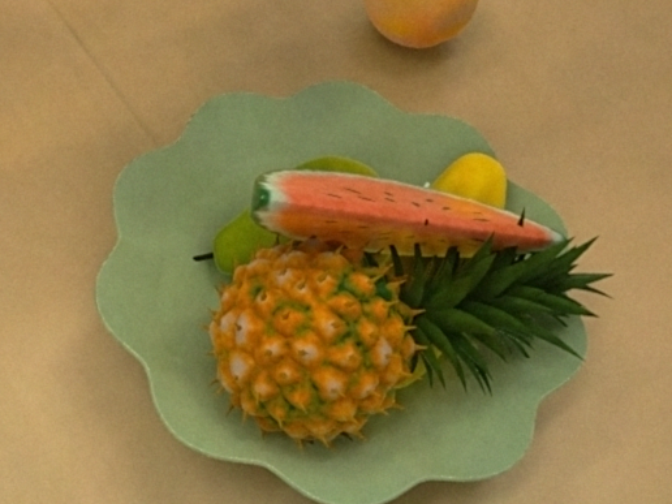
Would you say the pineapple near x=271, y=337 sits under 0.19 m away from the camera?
nope
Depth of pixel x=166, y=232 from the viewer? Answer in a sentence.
The depth is 0.459 m.
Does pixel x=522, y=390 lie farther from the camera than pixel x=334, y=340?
yep
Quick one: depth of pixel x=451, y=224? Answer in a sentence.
It's 0.394 m away.
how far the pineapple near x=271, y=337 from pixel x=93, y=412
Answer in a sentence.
My estimate is 0.118 m.
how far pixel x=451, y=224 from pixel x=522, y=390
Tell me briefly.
~0.093 m
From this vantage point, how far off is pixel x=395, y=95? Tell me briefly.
0.592 m from the camera.
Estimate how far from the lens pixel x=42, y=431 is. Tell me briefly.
Maybe 0.427 m.
